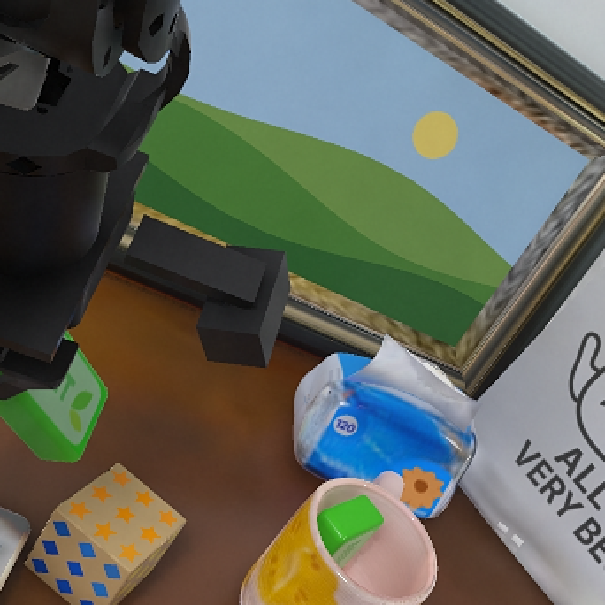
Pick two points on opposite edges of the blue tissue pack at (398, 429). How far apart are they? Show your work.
True size ≈ 16.2 cm
Opposite edges: (301, 380), (470, 465)
Size in pixels = √((470 − 301)² + (465 − 380)²) = 189 px
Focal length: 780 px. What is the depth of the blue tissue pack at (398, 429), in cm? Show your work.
Depth = focal length × true size ÷ size in pixels = 780 × 16.2 ÷ 189 = 66.9 cm
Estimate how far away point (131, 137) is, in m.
0.233
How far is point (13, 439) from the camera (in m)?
0.501
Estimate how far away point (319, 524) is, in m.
0.473
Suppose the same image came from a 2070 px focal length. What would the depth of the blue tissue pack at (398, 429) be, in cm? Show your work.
Depth = focal length × true size ÷ size in pixels = 2070 × 16.2 ÷ 189 = 177.4 cm
